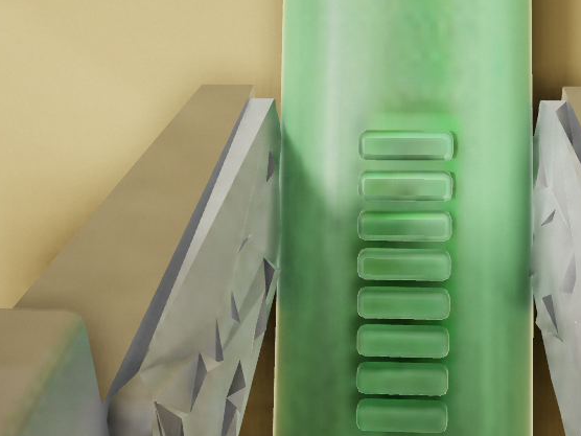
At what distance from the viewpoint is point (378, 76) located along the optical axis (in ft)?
0.208

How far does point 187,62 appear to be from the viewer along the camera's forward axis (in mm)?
92

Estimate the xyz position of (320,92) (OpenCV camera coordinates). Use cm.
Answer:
(0.2, -0.9, 6.4)

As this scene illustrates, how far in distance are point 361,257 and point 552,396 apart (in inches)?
1.60

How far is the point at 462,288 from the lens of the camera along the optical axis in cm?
6.5

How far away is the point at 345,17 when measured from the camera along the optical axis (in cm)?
6.3

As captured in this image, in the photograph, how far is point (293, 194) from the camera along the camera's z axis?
6.7cm

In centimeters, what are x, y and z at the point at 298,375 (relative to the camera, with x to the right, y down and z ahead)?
(0.1, 1.3, 6.8)

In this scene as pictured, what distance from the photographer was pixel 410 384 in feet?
0.212

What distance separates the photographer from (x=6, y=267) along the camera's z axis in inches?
3.89

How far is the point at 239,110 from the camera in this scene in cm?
6.7

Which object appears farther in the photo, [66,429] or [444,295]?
[444,295]

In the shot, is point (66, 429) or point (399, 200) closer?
point (66, 429)

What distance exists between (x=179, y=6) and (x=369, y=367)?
0.151 ft

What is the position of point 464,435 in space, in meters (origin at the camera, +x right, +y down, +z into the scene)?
(0.014, 0.017, 0.066)

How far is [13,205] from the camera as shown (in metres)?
0.098

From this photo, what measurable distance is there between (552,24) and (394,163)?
33mm

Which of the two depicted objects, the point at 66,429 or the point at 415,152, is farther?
the point at 415,152
